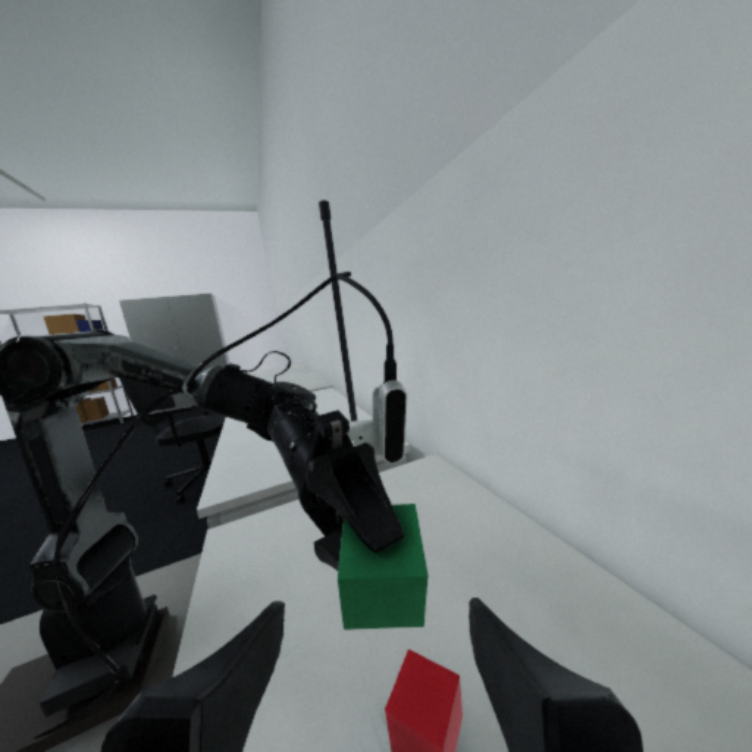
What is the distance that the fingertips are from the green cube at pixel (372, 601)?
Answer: Straight-line range from the fingertips to the green cube at pixel (372, 601): 31 mm.
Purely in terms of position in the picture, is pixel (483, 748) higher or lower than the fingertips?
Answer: Pixel (483, 748) is lower in the picture.
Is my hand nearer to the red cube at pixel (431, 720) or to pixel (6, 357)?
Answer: If you compare the red cube at pixel (431, 720) and pixel (6, 357), the one nearest the gripper jaws is the red cube at pixel (431, 720).
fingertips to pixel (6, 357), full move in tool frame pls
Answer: The TCP reaches pixel (6, 357) after a tool-frame translation of 371 mm to the left, 148 mm up and 140 mm forward.
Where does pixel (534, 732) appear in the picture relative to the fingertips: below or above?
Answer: Pixel (534, 732) appears below the fingertips in the picture.
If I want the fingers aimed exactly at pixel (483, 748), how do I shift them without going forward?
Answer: Relative to where the gripper currently aims, pixel (483, 748) lies 104 mm to the right and 230 mm down.
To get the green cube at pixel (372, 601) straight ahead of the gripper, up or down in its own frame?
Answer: To aim directly at the green cube at pixel (372, 601), the end effector must shift, in its own frame, down.
